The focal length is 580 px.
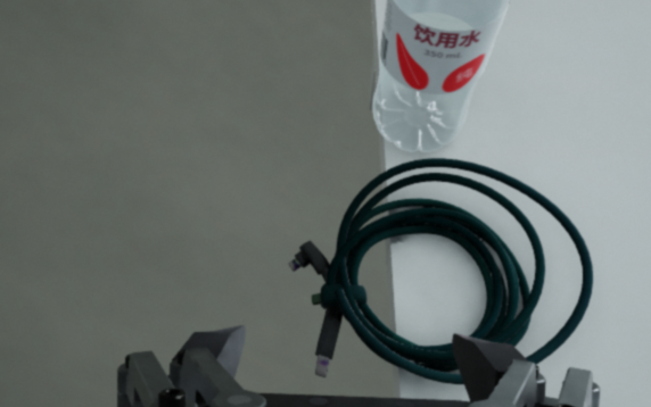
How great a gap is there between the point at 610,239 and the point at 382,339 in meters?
0.15

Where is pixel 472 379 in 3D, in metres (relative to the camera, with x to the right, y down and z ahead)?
(0.048, 0.057, 0.189)

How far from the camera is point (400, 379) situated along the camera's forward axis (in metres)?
0.29

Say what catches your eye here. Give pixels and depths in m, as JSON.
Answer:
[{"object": "clear plastic bottle", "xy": [445, 44], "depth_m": 0.265}, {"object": "coiled cable", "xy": [377, 339], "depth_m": 0.278}]

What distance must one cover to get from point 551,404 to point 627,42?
326mm

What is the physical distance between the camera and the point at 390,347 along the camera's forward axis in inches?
10.93

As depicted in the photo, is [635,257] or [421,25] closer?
[421,25]

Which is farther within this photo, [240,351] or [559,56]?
[559,56]

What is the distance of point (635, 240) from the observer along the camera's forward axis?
0.33 meters

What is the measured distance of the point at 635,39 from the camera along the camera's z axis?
0.40m

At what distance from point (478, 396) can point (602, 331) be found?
0.515ft

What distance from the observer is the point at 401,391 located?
29.0 cm

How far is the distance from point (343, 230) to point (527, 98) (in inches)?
6.39

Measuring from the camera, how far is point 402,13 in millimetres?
263

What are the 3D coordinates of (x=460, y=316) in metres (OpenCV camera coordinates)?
(0.072, 0.060, 0.308)

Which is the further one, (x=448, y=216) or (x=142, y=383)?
(x=448, y=216)

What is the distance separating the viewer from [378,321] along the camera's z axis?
0.957 ft

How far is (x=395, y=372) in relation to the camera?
307 mm
